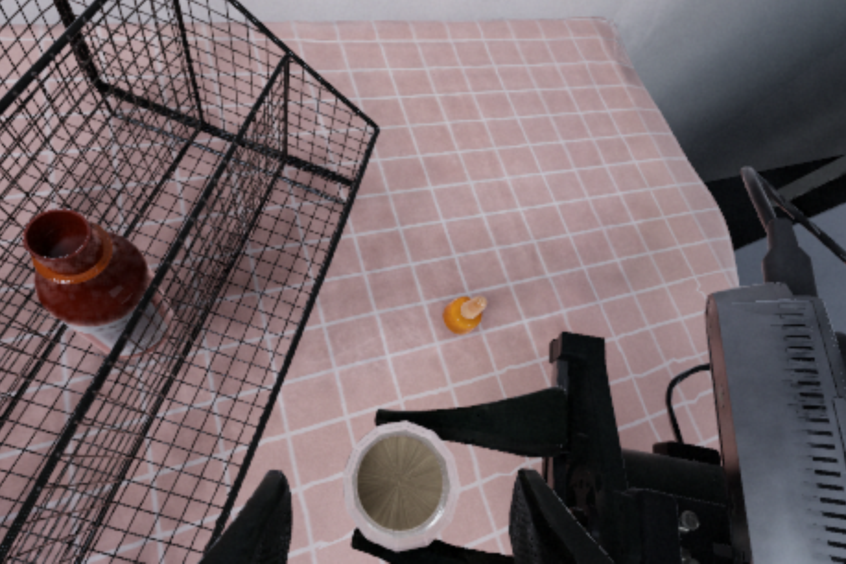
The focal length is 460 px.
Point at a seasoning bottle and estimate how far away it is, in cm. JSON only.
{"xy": [408, 493], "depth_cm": 15.0}
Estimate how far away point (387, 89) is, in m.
0.51
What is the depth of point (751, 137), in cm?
141.5
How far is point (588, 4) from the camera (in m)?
0.63
